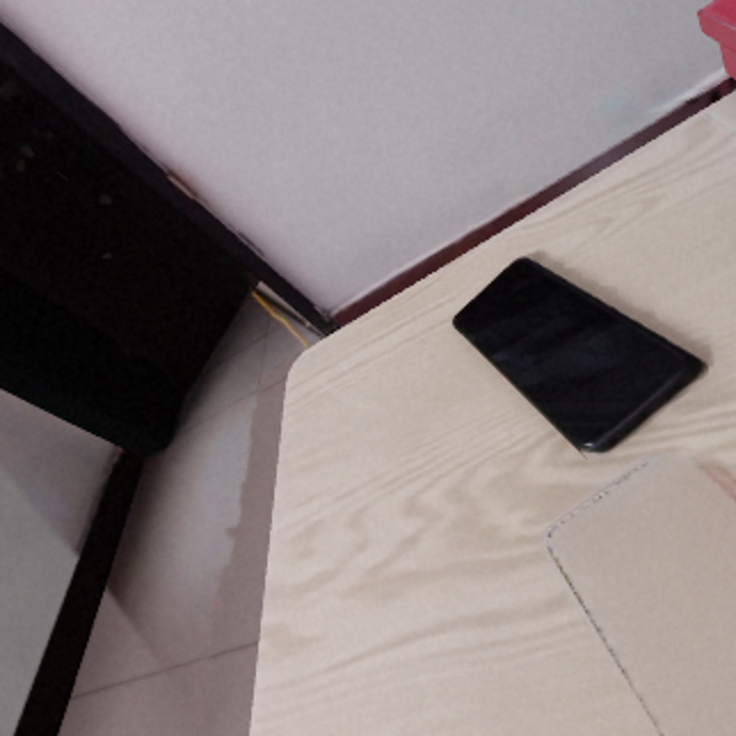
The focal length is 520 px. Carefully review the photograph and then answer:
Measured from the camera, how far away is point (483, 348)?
0.341m

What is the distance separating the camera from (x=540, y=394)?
0.938 feet

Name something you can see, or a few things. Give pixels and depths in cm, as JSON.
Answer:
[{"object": "black phone", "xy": [577, 380], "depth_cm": 27.1}]

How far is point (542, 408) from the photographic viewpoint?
28.0cm

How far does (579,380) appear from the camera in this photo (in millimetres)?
270

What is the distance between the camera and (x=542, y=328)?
30.9 cm

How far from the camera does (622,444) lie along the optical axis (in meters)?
0.239

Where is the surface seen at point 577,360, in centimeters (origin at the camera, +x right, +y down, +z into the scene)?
(20.0, -0.4, 27.7)

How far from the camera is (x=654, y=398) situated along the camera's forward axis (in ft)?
0.754

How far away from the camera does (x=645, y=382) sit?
0.779ft
